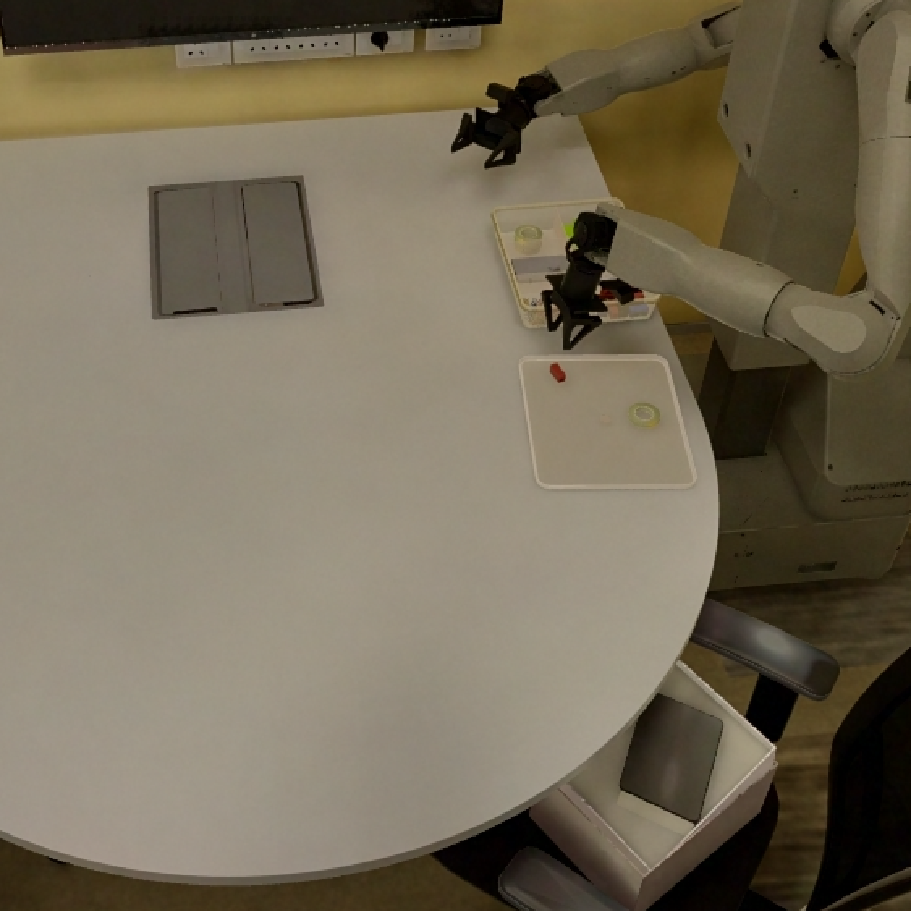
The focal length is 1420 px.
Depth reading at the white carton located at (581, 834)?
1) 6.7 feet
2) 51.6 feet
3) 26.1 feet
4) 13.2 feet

1)

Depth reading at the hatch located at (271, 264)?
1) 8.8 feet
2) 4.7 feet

1)

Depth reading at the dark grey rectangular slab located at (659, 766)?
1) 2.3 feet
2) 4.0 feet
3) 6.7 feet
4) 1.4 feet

3)

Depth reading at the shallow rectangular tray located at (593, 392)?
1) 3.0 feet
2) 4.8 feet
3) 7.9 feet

3)

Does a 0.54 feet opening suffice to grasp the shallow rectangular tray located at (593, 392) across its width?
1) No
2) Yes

1)

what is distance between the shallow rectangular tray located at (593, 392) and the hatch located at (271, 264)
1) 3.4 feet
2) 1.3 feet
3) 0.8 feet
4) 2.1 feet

4)

